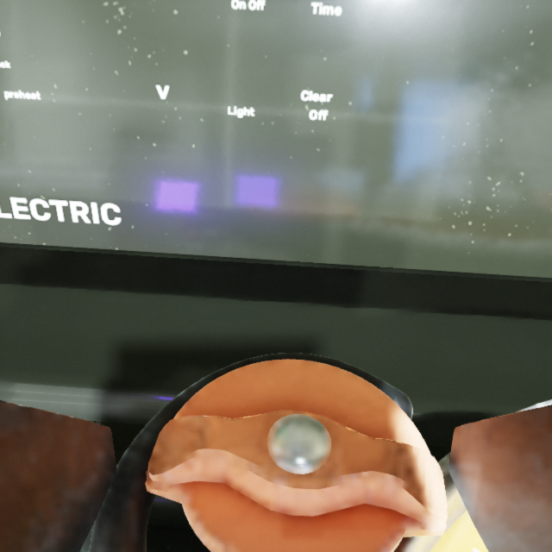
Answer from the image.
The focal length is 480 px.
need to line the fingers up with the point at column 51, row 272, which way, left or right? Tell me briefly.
I'm going with left.
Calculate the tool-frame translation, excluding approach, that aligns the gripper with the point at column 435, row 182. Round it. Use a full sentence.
Move the gripper 5 centimeters to the right and 5 centimeters up.
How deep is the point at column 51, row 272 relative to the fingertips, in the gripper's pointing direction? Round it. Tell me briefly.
13 centimeters along the approach axis.
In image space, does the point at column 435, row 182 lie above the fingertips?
Yes.
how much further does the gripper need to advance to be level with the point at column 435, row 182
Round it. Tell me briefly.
I'd say 7 centimeters.
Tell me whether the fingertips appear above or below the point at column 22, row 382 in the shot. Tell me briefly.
The fingertips appear below the point at column 22, row 382 in the shot.
